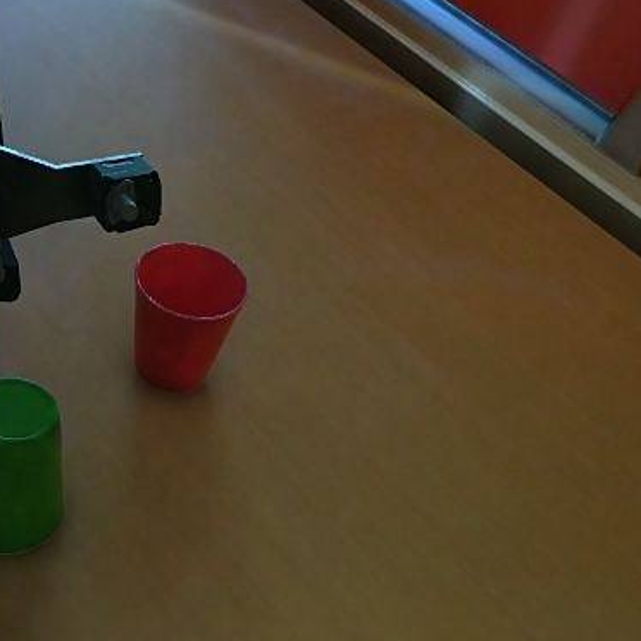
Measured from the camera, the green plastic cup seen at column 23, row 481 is 59.2 centimeters away.
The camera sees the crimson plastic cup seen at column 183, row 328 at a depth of 69.7 centimeters.
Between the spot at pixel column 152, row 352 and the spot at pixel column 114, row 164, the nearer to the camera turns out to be the spot at pixel column 114, row 164.
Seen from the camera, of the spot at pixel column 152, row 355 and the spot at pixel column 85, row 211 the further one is the spot at pixel column 152, row 355.
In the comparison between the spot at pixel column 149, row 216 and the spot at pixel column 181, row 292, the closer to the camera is the spot at pixel column 149, row 216.
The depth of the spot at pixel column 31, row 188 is 46.3 centimeters.
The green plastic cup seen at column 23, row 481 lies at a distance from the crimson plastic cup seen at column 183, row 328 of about 15.4 centimeters.
